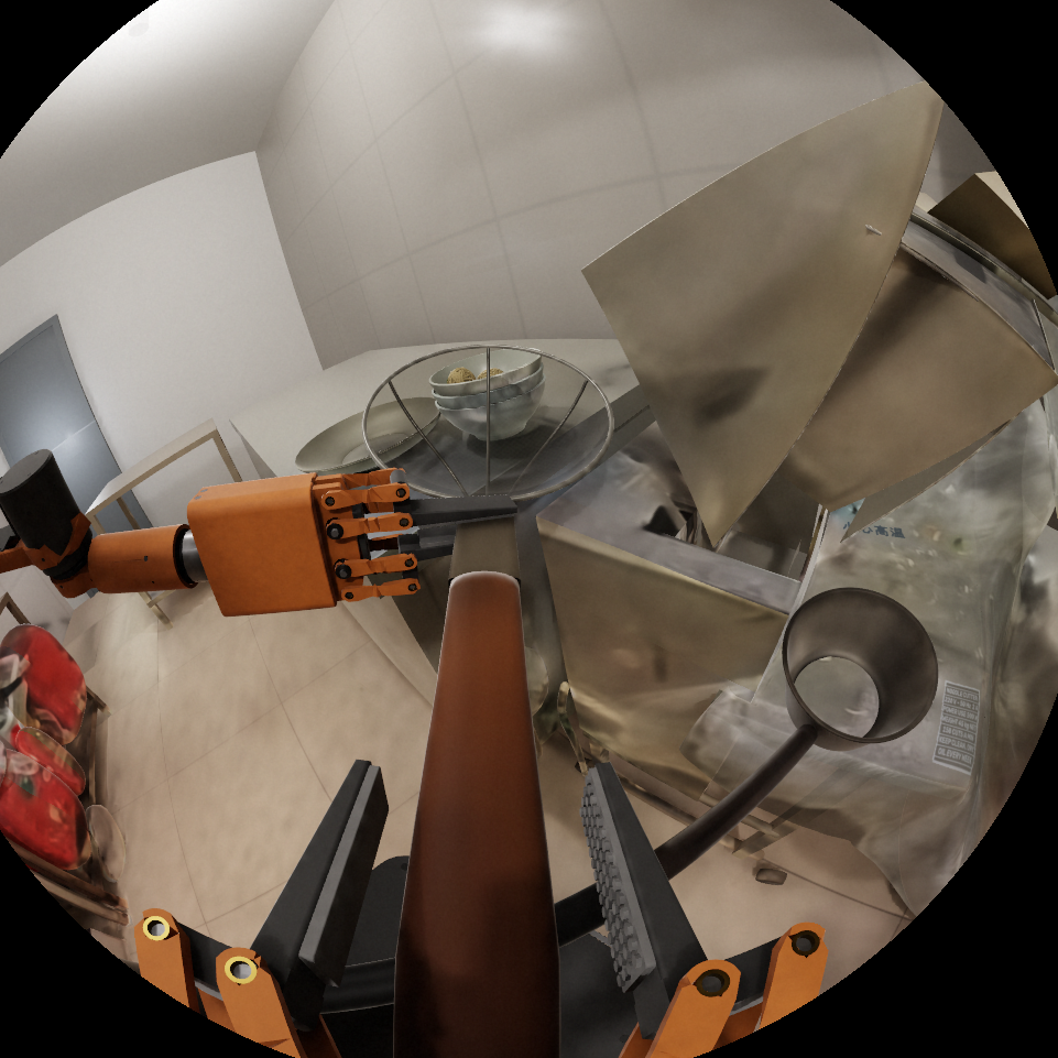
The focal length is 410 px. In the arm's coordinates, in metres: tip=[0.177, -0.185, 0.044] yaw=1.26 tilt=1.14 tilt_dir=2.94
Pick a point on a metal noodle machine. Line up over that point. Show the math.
Metal noodle machine: pixel (824, 347)
Spot straight below the gripper: (495, 795)
Gap right in the picture ≈ 0.219 m
Gap up in the picture ≈ 0.153 m
Picture right, in the arm's axes = (cos(yaw), sin(yaw)) = (cos(1.26), sin(1.26)) = (0.306, 0.952)
Picture up, in the arm's axes = (-sin(yaw), cos(yaw)) = (-0.952, 0.306)
Move = gap right × picture right + gap up × picture up = 0.219 × (0.306, 0.952) + 0.153 × (-0.952, 0.306) = (-0.079, 0.255) m
Target = tip + move = (0.177, -0.185) + (-0.079, 0.255) = (0.098, 0.070) m
Length of the move = √((-0.079)² + 0.255²) = 0.267 m
Lined up already (within 0.02 m)? 0.267 ≥ 0.02, so no
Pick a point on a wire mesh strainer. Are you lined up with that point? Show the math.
Wire mesh strainer: pixel (478, 741)
Spot straight below the gripper: (495, 795)
Gap right in the picture ≈ -0.001 m
Gap up in the picture ≈ 0.013 m
Picture right, in the arm's axes = (cos(yaw), sin(yaw)) = (cos(1.26), sin(1.26)) = (0.306, 0.952)
Picture up, in the arm's axes = (-sin(yaw), cos(yaw)) = (-0.952, 0.306)
Move = gap right × picture right + gap up × picture up = -0.001 × (0.306, 0.952) + 0.013 × (-0.952, 0.306) = (-0.013, 0.003) m
Target = tip + move = (0.177, -0.185) + (-0.013, 0.003) = (0.164, -0.182) m
Length of the move = √((-0.013)² + 0.003²) = 0.013 m
Lined up (within 0.02 m)? 0.013 < 0.02, so yes
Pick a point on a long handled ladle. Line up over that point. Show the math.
Long handled ladle: pixel (896, 676)
Spot straight below the gripper: (495, 795)
Gap right in the picture ≈ 0.326 m
Gap up in the picture ≈ 0.057 m
Picture right, in the arm's axes = (cos(yaw), sin(yaw)) = (cos(1.26), sin(1.26)) = (0.306, 0.952)
Picture up, in the arm's axes = (-sin(yaw), cos(yaw)) = (-0.952, 0.306)
Move = gap right × picture right + gap up × picture up = 0.326 × (0.306, 0.952) + 0.057 × (-0.952, 0.306) = (0.045, 0.328) m
Target = tip + move = (0.177, -0.185) + (0.045, 0.328) = (0.222, 0.143) m
Length of the move = √(0.045² + 0.328²) = 0.331 m
Lined up already (within 0.02 m)? 0.331 ≥ 0.02, so no
